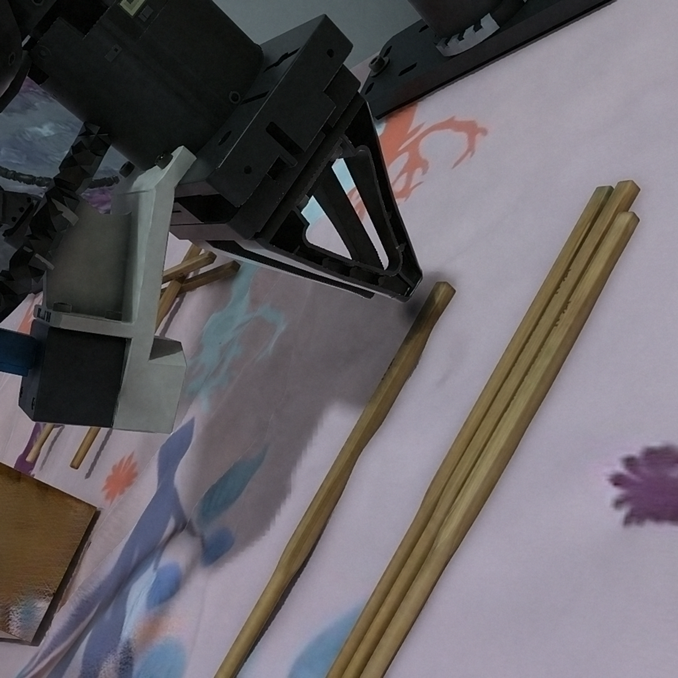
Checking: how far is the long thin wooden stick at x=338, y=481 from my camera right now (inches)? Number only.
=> 11.9
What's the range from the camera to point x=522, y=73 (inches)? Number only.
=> 15.4
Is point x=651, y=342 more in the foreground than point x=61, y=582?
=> Yes.
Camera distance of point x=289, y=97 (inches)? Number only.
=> 9.0
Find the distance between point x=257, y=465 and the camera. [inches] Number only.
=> 14.3
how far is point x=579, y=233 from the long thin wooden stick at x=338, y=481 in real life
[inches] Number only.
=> 5.0
